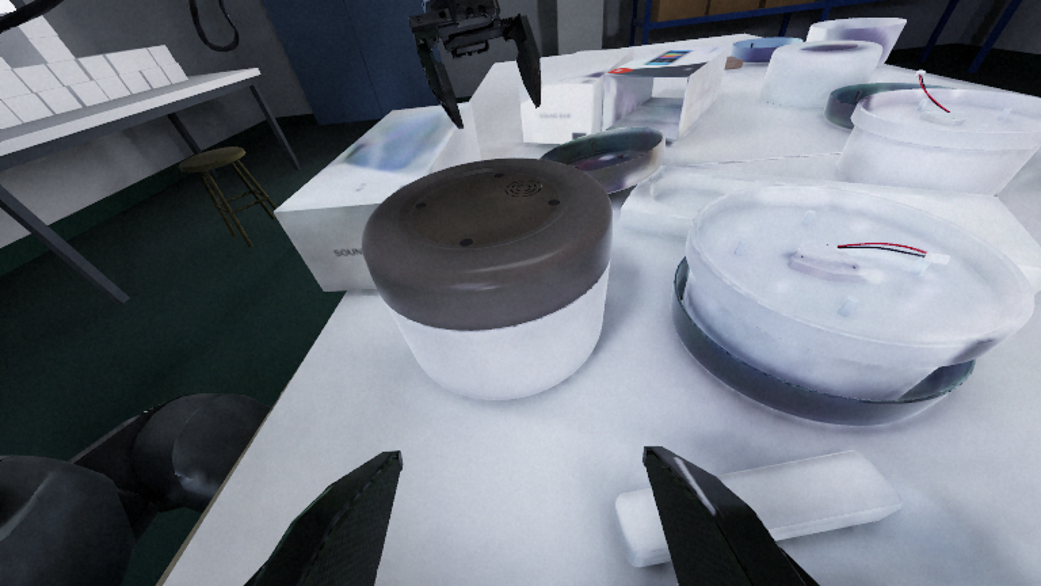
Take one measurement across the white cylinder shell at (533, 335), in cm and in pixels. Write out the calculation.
True span ≈ 13.4 cm
Edge pixels: (415, 356), (601, 323)
Span in pixels = sqrt((601 - 415)^2 + (356 - 323)^2) = 189 px
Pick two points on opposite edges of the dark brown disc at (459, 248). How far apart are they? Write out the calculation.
True span ≈ 14.6 cm
Edge pixels: (367, 264), (612, 224)
Span in pixels = sqrt((612 - 367)^2 + (264 - 224)^2) = 248 px
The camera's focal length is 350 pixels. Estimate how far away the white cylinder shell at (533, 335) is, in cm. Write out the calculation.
Distance = focal length * true span / span in pixels = 350 * 13.4 / 189 = 24.8 cm
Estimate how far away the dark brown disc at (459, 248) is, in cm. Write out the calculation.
Distance = focal length * true span / span in pixels = 350 * 14.6 / 248 = 20.6 cm
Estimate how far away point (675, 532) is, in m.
0.072
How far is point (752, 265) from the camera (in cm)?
23.8
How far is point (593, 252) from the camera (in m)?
0.198
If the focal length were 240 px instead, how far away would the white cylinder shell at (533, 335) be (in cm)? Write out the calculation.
Distance = focal length * true span / span in pixels = 240 * 13.4 / 189 = 17.0 cm
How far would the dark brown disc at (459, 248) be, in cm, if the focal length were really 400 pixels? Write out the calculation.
Distance = focal length * true span / span in pixels = 400 * 14.6 / 248 = 23.5 cm
